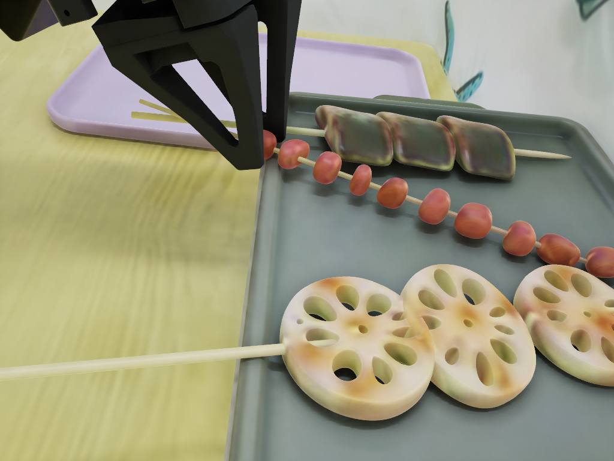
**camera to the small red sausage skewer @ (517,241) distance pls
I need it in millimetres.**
246 mm

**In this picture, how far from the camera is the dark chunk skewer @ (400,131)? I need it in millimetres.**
298 mm

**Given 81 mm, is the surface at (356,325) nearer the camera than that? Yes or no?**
No

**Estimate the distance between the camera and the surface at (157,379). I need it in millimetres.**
263 mm

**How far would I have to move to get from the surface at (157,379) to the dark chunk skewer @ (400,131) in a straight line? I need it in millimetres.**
174 mm

